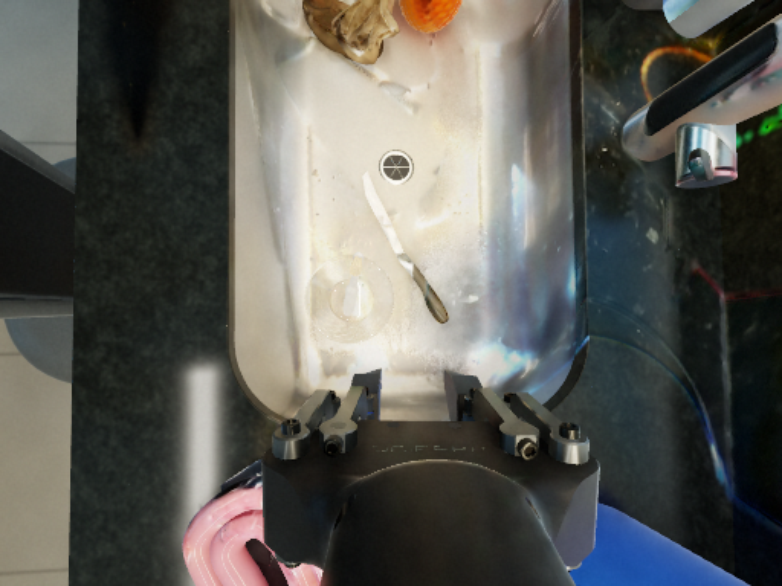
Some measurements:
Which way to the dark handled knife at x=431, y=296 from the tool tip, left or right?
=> The answer is right.
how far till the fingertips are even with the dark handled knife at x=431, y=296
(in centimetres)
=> Close to 29 cm.
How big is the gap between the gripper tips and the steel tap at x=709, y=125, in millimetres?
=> Distance is 309 mm.
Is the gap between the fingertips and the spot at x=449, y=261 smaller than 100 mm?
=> no
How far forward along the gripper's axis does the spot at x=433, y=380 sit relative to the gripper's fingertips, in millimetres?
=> Around 273 mm forward.
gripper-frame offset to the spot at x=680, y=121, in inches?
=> The gripper should go 9 in right, 7 in up and 5 in forward.
